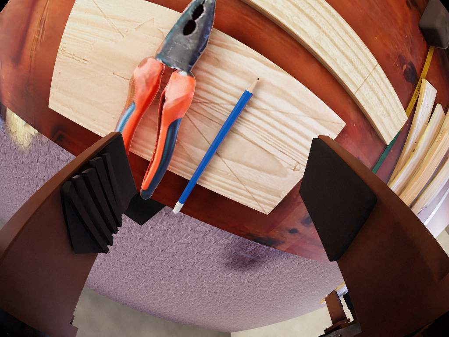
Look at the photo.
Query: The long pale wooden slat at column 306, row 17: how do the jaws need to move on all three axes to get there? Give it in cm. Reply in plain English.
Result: In the end effector's own frame, reaching the long pale wooden slat at column 306, row 17 takes a move of 7.0 cm to the right, 8.5 cm up and 9.8 cm forward.
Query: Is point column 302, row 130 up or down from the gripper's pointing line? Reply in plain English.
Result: In the tool frame, pointing straight at point column 302, row 130 requires the gripper to move down.
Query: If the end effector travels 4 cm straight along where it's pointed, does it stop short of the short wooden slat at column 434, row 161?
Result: yes
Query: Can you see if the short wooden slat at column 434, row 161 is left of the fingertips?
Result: no
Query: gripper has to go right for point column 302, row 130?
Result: yes
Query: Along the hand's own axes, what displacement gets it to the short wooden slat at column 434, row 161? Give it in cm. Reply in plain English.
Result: Measured from the fingertips in gripper coordinates, the short wooden slat at column 434, row 161 lies 35.1 cm to the right, 4.4 cm down and 9.2 cm forward.
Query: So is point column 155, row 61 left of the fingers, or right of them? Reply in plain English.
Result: Relative to the gripper, point column 155, row 61 is on the left.
